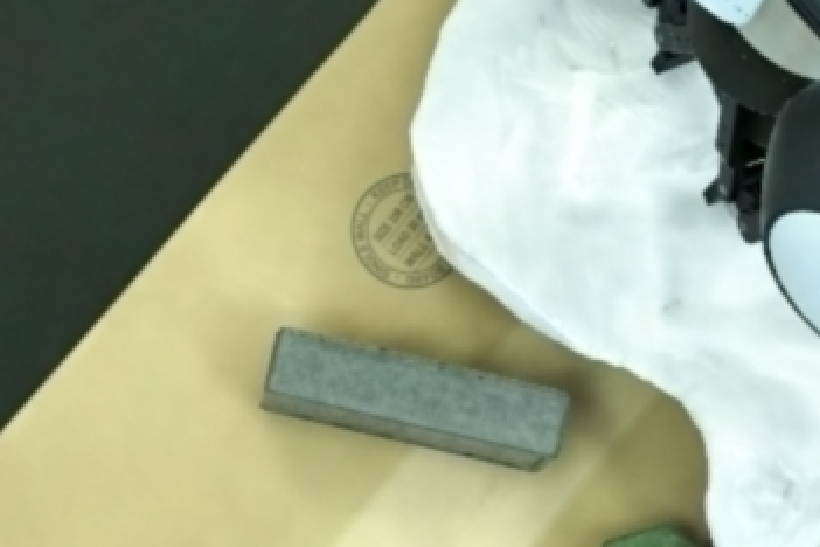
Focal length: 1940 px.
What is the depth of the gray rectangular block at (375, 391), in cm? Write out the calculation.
Physical span ≈ 12.5 cm
Opposite edges: (269, 367), (562, 434)
Span in the image = √((562 - 269)² + (434 - 367)²) = 301 px
Distance from the camera = focal length · physical span / span in the image = 1940 · 12.5 / 301 = 80.6 cm
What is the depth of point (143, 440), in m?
0.833
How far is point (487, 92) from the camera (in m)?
0.839
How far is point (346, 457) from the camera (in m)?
0.846
